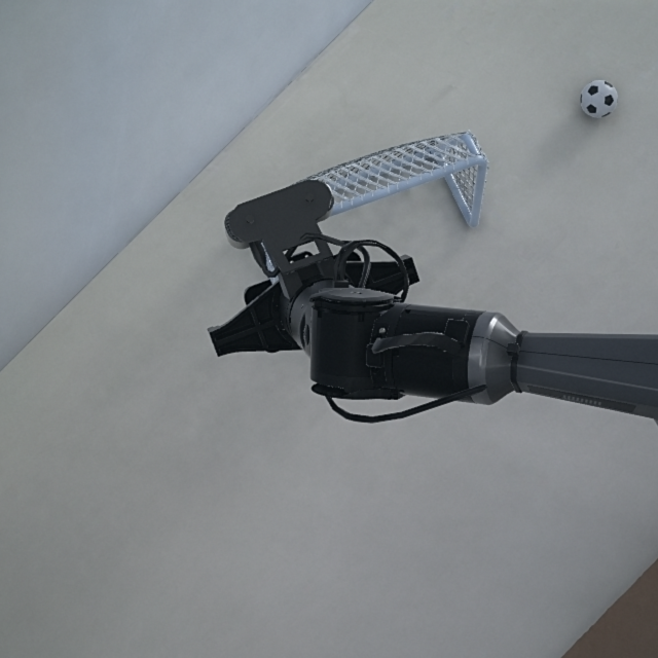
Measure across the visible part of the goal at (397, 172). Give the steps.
Physical span ≈ 13.3 cm
Edge pixels: (330, 167), (486, 180)
Span in pixels = √((486 - 330)² + (180 - 167)²) = 157 px
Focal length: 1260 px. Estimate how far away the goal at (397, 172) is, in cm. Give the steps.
Distance = focal length × physical span / span in pixels = 1260 × 13.3 / 157 = 106.7 cm
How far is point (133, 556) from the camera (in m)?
1.030
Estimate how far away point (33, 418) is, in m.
1.076
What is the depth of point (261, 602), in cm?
101.6
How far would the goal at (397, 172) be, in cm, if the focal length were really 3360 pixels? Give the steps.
Distance = focal length × physical span / span in pixels = 3360 × 13.3 / 157 = 284.6 cm
